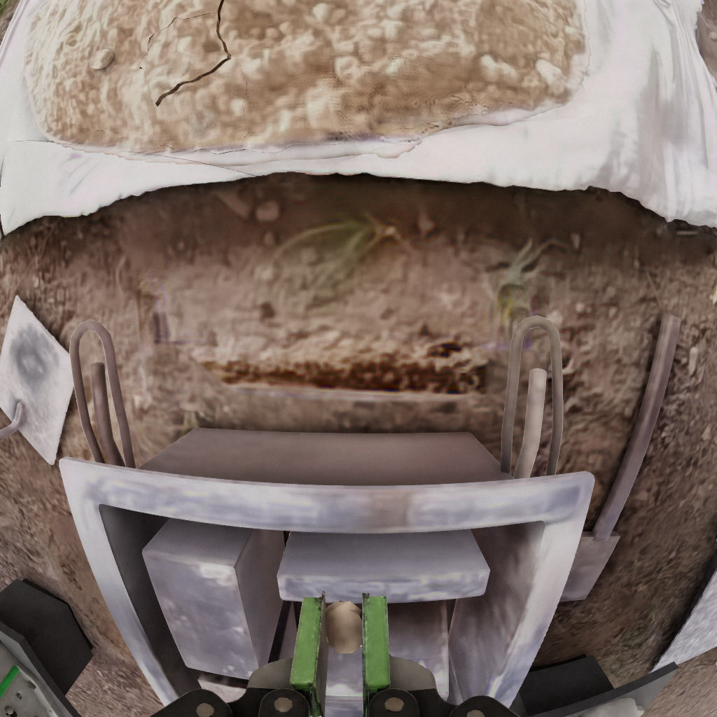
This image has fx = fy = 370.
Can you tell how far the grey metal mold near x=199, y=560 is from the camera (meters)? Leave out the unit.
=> 0.13
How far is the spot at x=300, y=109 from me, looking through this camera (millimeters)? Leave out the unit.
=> 186
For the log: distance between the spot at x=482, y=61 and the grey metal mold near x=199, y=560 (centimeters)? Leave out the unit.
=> 32
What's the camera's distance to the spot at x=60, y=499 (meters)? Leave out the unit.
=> 0.29
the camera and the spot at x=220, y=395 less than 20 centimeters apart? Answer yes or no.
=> No.
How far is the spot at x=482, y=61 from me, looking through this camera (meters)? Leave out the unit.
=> 0.17
